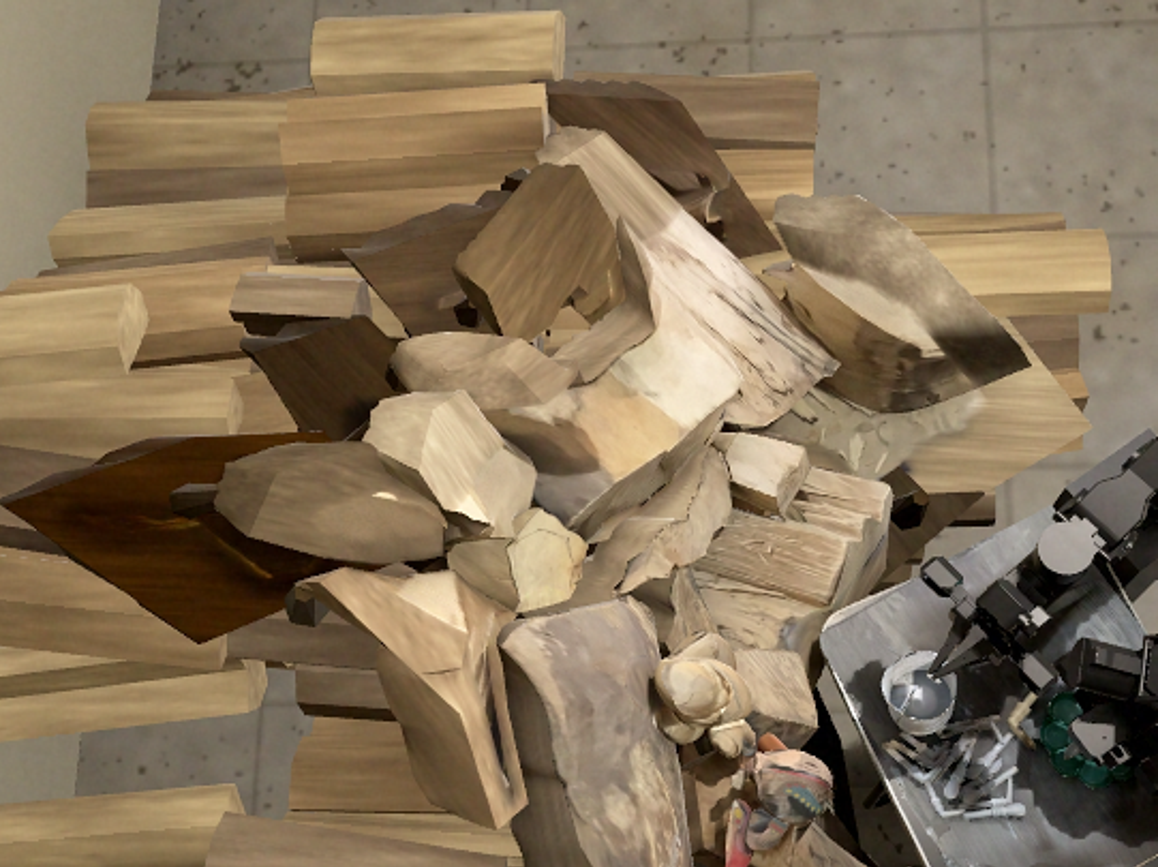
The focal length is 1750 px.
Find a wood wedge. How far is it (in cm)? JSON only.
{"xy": [424, 651], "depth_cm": 199.2}
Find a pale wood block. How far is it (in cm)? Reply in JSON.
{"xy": [433, 433], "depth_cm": 207.6}
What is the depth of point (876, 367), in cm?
243.6
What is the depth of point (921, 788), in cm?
213.4
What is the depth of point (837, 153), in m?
3.206
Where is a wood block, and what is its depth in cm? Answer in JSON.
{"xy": [313, 508], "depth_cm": 206.8}
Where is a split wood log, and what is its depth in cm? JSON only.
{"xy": [951, 339], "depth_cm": 229.3}
